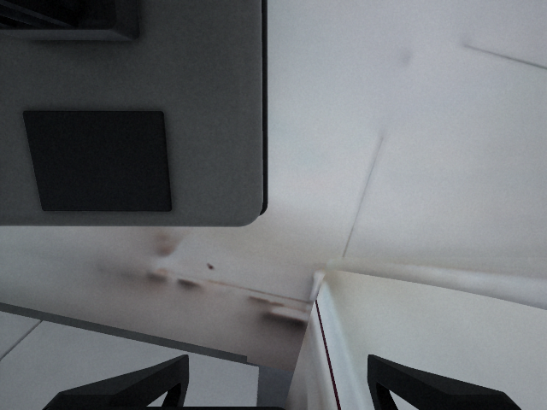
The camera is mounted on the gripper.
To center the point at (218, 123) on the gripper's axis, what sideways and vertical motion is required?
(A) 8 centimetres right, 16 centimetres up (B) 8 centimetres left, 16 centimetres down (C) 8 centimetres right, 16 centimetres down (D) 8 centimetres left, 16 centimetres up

D

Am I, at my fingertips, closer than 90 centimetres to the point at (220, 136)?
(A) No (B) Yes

B

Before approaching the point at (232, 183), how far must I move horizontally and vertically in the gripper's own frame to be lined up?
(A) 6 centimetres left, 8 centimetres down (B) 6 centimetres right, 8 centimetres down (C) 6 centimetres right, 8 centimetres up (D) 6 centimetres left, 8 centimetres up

D

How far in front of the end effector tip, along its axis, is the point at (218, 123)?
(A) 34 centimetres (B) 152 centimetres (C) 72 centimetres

A

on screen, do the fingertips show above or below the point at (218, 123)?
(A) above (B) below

B

